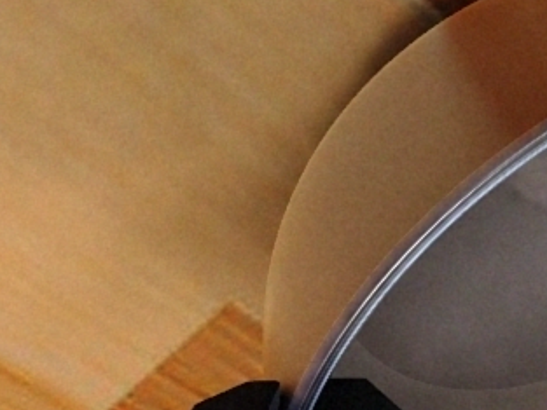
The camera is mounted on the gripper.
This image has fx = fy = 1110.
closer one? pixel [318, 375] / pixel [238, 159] pixel [318, 375]
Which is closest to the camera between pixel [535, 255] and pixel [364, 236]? pixel [364, 236]
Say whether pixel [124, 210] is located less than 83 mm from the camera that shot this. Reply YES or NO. NO
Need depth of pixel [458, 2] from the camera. about 168 mm
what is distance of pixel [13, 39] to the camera about 157 mm
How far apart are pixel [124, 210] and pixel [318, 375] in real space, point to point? about 67 mm
